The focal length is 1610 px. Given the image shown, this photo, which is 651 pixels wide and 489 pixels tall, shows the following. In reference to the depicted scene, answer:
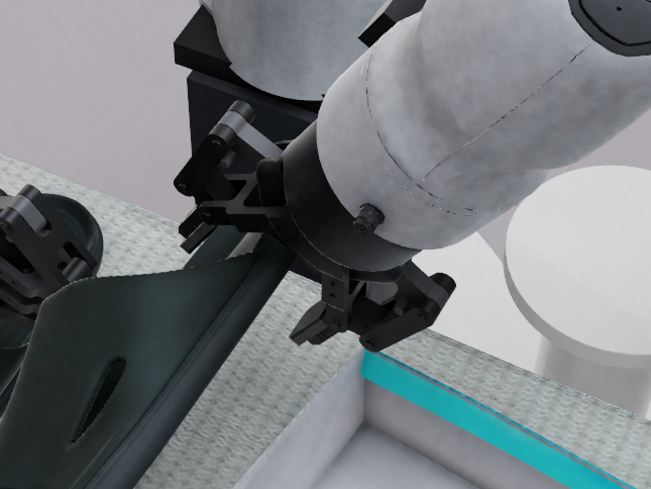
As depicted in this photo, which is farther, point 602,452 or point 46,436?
point 602,452

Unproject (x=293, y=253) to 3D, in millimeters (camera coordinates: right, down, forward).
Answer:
(-16, 4, 804)

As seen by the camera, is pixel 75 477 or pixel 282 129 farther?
pixel 282 129

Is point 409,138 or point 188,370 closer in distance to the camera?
point 409,138

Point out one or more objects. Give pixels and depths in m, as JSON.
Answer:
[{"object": "dark sandal", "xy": [161, 335], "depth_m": 0.757}]

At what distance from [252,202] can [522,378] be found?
329 millimetres

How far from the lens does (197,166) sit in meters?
0.757

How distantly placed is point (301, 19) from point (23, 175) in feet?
0.737

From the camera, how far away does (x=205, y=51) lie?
3.903 ft

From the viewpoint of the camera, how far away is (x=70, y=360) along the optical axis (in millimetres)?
759

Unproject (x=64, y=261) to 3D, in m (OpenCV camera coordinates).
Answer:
(-0.138, 0.009, 0.848)

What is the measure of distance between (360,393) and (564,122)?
0.427 meters

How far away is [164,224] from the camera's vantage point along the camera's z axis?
111.2cm

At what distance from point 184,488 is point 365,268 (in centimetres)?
32.0

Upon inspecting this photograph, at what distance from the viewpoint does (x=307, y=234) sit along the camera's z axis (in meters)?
0.707

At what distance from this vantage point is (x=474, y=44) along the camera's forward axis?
0.571 meters

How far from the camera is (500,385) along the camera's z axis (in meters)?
1.034

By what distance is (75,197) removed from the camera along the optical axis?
112.5 centimetres
